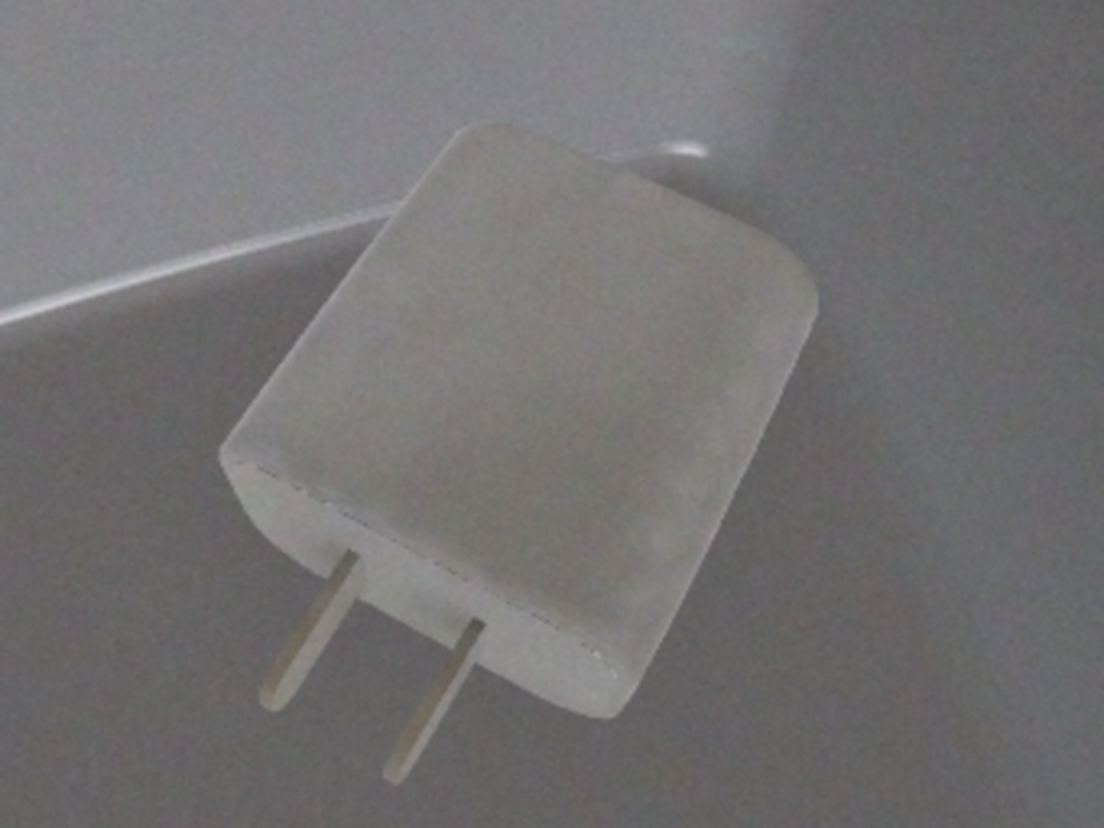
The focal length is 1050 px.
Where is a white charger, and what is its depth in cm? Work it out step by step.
Position in the image: (579, 326)
Edges: (284, 360), (697, 567)
Apparent size = √((697 - 284)² + (567 - 360)²) = 462 px
Actual size ≈ 3.9 cm
Distance = focal length × actual size / apparent size = 1050 × 3.9 / 462 = 8.9 cm
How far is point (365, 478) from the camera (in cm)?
8.4
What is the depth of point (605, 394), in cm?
8.7
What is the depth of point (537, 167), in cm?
9.7
